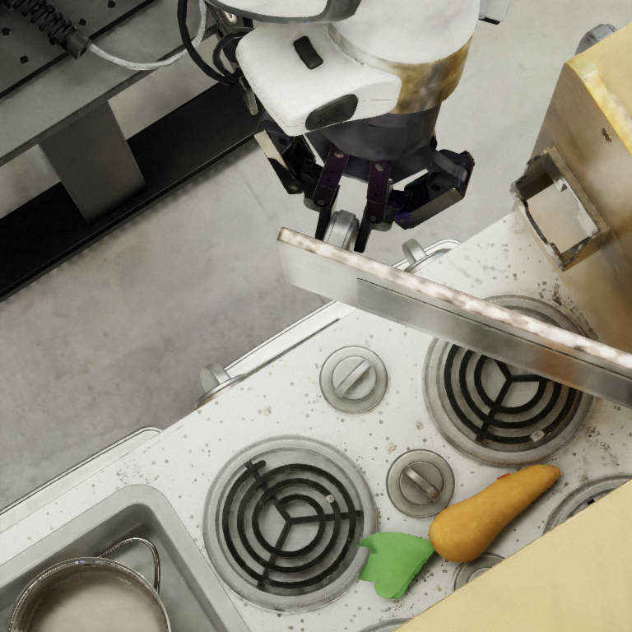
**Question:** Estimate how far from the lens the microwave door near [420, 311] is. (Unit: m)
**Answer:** 1.44

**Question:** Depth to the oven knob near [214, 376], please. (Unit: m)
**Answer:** 1.82

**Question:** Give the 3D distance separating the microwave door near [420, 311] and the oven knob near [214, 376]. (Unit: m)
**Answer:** 0.41

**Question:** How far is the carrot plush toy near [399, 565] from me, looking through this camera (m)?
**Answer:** 1.74

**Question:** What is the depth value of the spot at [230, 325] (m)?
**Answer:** 2.36

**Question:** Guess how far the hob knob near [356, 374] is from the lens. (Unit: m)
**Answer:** 1.76

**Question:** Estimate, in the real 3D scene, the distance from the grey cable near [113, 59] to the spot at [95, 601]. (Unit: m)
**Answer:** 0.45

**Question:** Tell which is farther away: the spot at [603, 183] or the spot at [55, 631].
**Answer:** spot at [55, 631]

